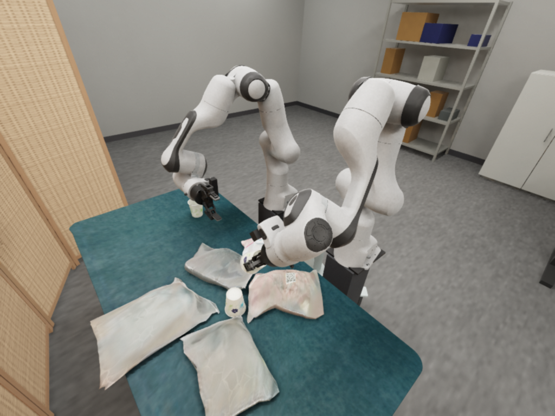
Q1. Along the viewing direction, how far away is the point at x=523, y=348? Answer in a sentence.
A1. It's about 1.62 metres away.

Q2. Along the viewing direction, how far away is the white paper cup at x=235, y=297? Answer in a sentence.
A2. It's about 0.89 metres away.

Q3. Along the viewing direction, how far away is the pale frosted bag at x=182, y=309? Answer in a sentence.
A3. It's about 0.89 metres away.

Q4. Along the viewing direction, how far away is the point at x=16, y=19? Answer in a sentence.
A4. It's about 1.29 metres away.

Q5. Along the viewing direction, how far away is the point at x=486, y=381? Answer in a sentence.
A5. It's about 1.46 metres away.

